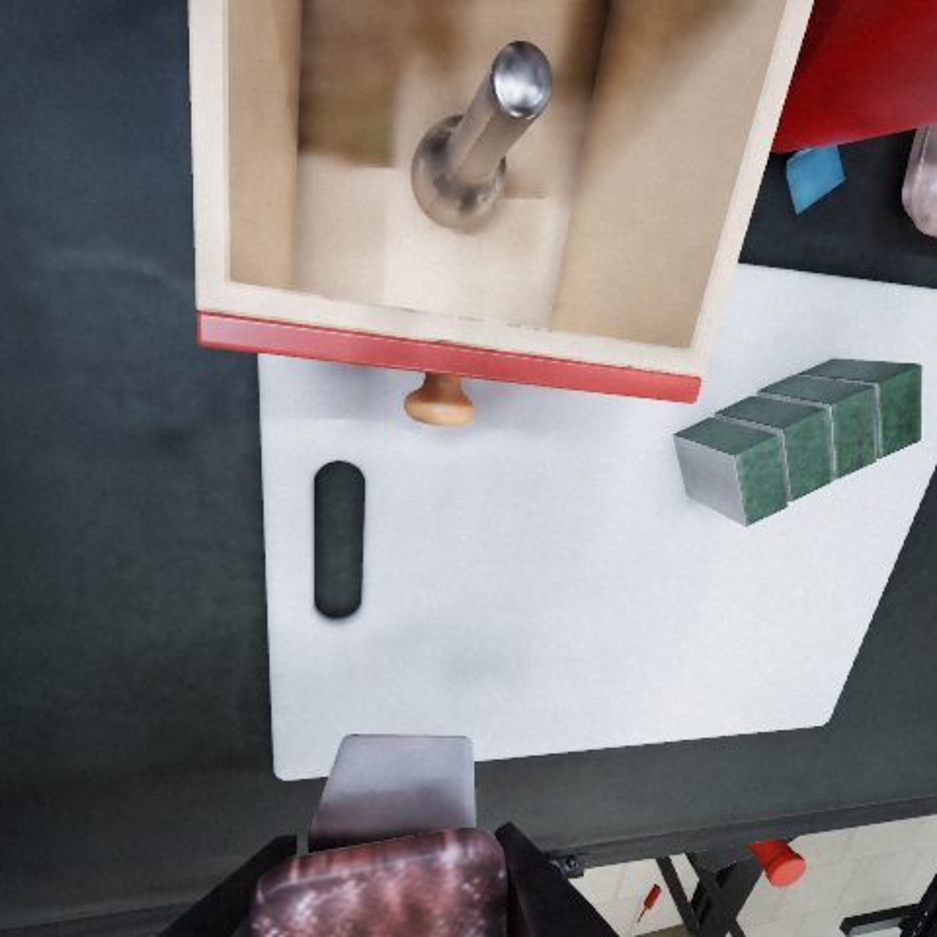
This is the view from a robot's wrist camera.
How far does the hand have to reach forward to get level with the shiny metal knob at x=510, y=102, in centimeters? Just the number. 2.9
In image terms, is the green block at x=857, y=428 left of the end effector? no
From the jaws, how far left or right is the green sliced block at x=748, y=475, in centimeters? 13.5 to the right
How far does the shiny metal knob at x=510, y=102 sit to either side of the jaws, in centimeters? 2.4 to the right
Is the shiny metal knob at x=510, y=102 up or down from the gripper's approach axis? up
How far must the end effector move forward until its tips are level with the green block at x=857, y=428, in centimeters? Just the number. 10.8
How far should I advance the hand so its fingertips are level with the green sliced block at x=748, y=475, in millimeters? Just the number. 102
